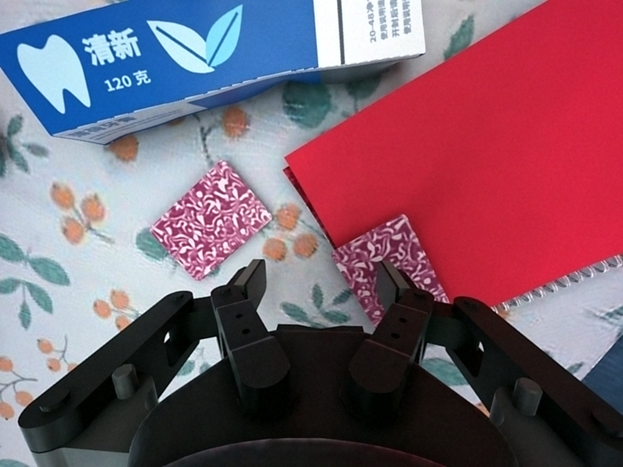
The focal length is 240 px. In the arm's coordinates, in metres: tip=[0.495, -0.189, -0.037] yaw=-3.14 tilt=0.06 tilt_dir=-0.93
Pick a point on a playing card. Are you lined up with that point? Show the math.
Playing card: at (218, 225)
Where the gripper would land: (322, 253)
Gap right in the image ≈ -0.082 m
Gap up in the image ≈ 0.023 m
Image right, in the arm's axes = (cos(yaw), sin(yaw)) = (cos(-3.14), sin(-3.14)) = (-1.000, -0.002)
Image up, in the arm's axes = (-sin(yaw), cos(yaw)) = (0.002, -1.000)
Move = gap right × image right + gap up × image up = -0.082 × (-1.000, -0.002) + 0.023 × (0.002, -1.000) = (0.082, -0.023) m
Goal = tip + move = (0.495, -0.189) + (0.082, -0.023) = (0.577, -0.212) m
Distance to move = √(0.082² + (-0.023)²) = 0.085 m
Lined up (within 0.02 m)? 0.085 ≥ 0.02, so no
